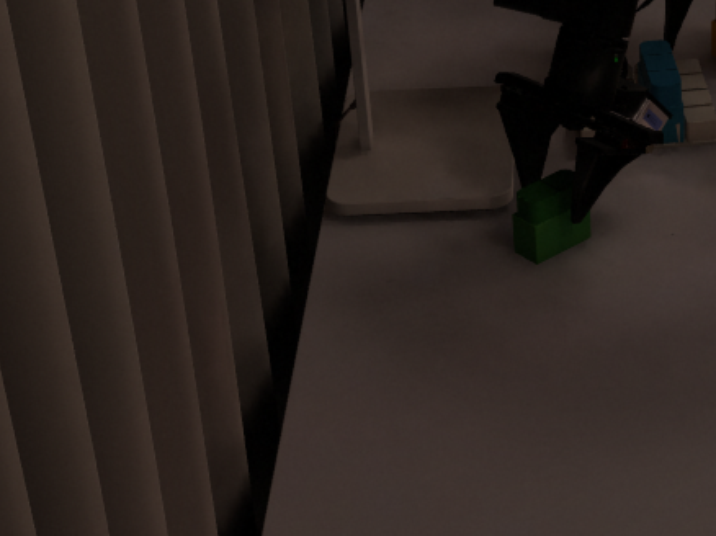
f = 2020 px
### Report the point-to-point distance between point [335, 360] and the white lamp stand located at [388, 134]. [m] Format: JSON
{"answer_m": 0.33}

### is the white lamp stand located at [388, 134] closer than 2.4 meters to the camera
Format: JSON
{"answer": true}

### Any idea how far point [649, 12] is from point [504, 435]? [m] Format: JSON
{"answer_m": 0.72}

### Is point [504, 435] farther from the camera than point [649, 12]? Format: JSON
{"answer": false}

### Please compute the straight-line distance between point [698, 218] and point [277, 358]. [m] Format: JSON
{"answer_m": 0.40}

